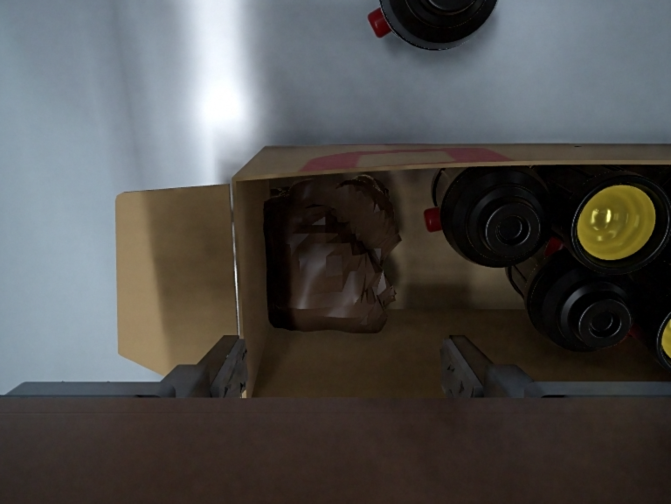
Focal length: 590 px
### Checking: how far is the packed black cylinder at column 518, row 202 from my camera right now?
Its depth is about 19.1 cm.

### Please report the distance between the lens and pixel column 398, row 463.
The camera is 6.7 cm from pixel column 398, row 463.

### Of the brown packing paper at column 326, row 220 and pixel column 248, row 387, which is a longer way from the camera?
the brown packing paper at column 326, row 220

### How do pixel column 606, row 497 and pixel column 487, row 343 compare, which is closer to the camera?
It's pixel column 606, row 497.

